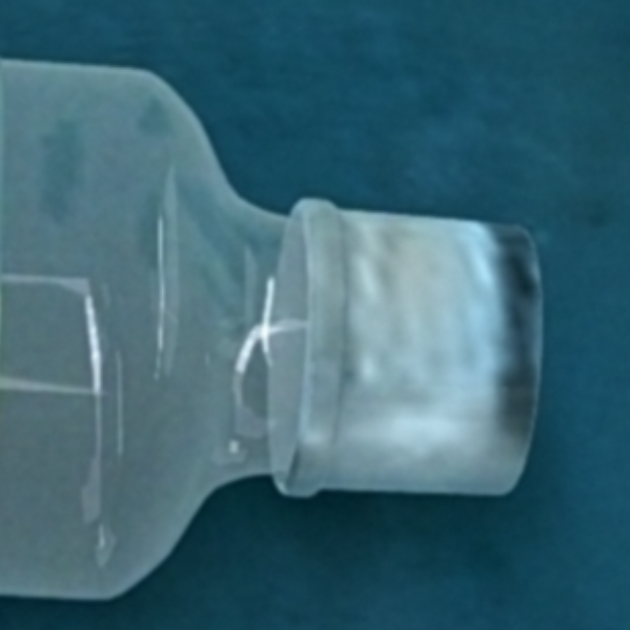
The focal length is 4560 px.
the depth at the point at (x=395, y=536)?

553 mm

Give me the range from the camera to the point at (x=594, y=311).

576 mm

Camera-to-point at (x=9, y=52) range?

583 mm

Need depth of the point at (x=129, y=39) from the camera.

587 mm

